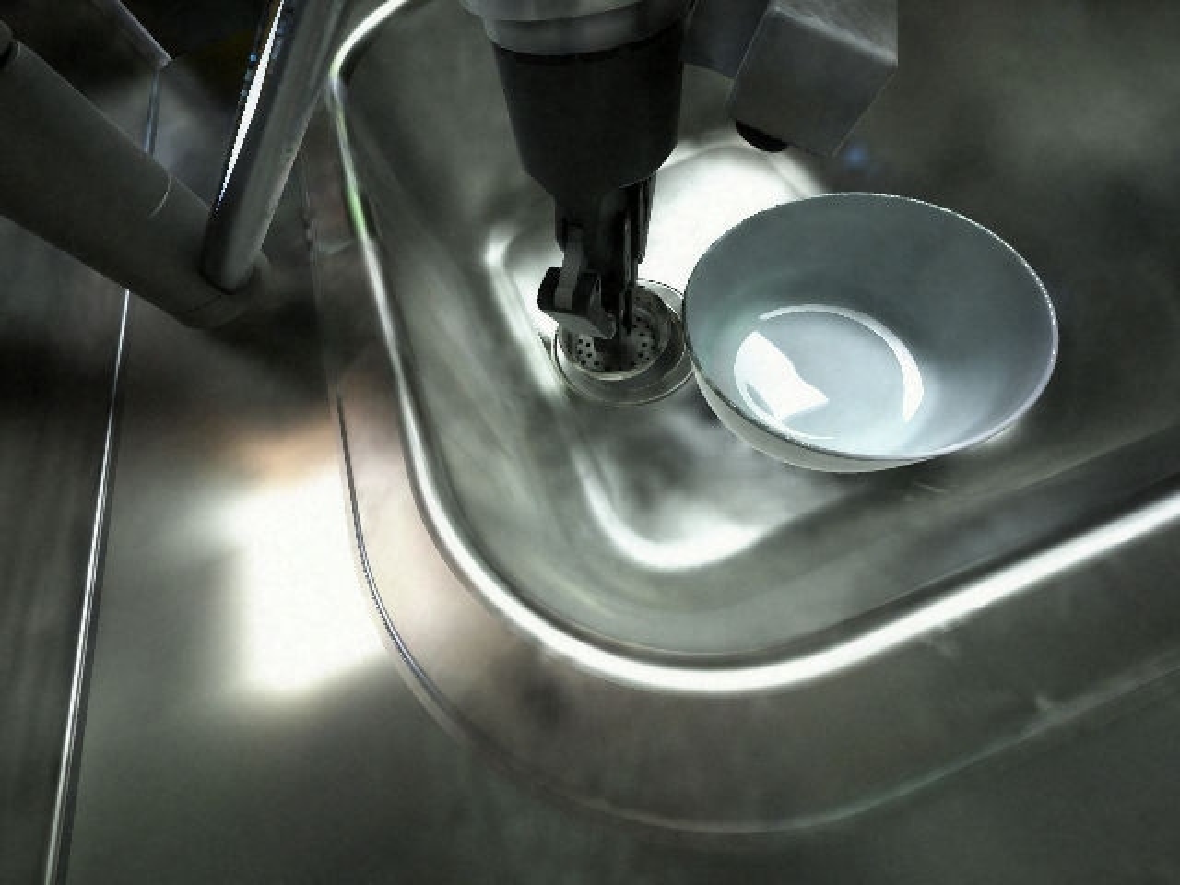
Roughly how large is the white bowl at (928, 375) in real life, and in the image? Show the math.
Real size: about 17.9 cm
Opposite edges: (693, 371), (1043, 283)
Apparent size = sqrt((1043 - 693)^2 + (371 - 283)^2) = 361 px
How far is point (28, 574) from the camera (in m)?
0.117
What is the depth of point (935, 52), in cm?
24.2
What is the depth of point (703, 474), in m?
0.261
